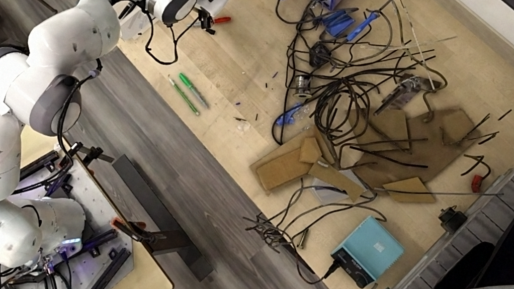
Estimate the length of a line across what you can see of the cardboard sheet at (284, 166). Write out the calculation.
Physical size: about 6.9 cm
Edge pixels: (280, 156), (290, 179)
Size in pixels = sqrt((290 - 280)^2 + (179 - 156)^2) = 25 px
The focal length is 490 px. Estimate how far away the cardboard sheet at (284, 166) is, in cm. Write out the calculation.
Distance from the camera = focal length * physical size / size in pixels = 490 * 6.9 / 25 = 135.2 cm
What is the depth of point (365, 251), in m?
1.181
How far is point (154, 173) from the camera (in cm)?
234.2
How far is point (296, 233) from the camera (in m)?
1.274
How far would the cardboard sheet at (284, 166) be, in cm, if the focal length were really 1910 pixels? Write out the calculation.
Distance from the camera = focal length * physical size / size in pixels = 1910 * 6.9 / 25 = 527.2 cm
